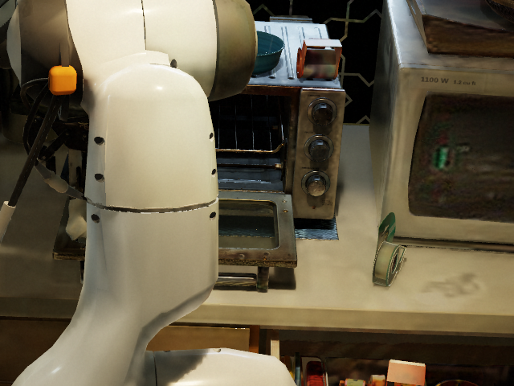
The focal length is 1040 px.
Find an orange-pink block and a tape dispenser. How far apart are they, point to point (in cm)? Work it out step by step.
Orange-pink block: at (416, 377), depth ≈ 154.4 cm
Tape dispenser: at (386, 272), depth ≈ 151.9 cm
Gap in the image plane ≈ 16.4 cm
Depth gap = 154.4 − 151.9 = 2.5 cm
Straight-line distance = √(gap in the image plane² + depth gap²) = √(16.4² + 2.5²) = 16.6 cm
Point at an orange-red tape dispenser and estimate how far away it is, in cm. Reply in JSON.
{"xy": [319, 57], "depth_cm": 156.7}
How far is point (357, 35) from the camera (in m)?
1.98
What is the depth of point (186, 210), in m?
0.83
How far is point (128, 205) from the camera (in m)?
0.82
